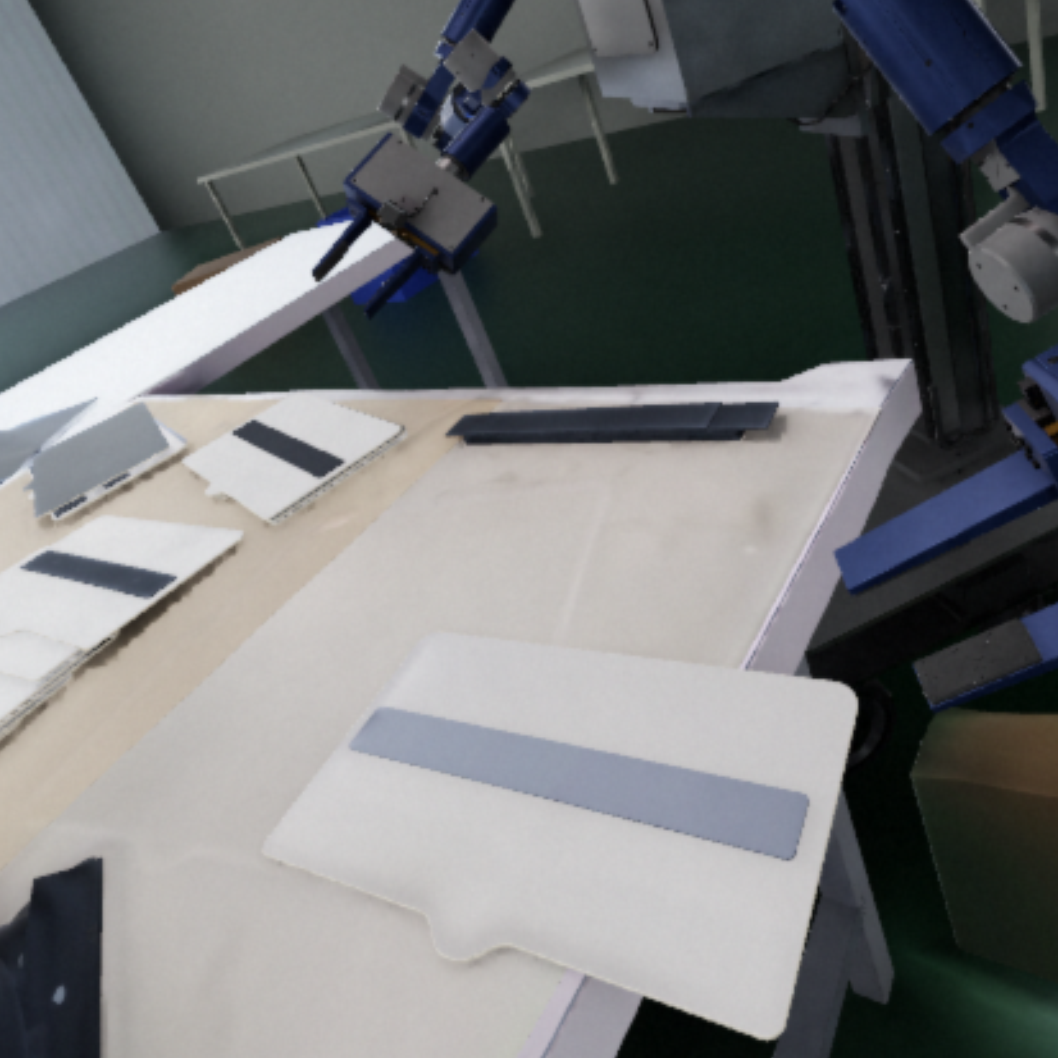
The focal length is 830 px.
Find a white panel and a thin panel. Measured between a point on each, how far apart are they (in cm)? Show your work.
White panel: at (39, 654), depth ≈ 67.5 cm
Thin panel: at (664, 885), depth ≈ 34.9 cm
Gap in the image plane ≈ 47.1 cm
Depth gap = 67.5 - 34.9 = 32.6 cm
Straight-line distance = √(gap in the image plane² + depth gap²) = √(47.1² + 32.6²) = 57.3 cm
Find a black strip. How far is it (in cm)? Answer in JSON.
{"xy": [552, 421], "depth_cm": 73.3}
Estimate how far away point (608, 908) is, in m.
0.349
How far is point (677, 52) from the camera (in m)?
0.806
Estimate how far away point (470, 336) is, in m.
2.082
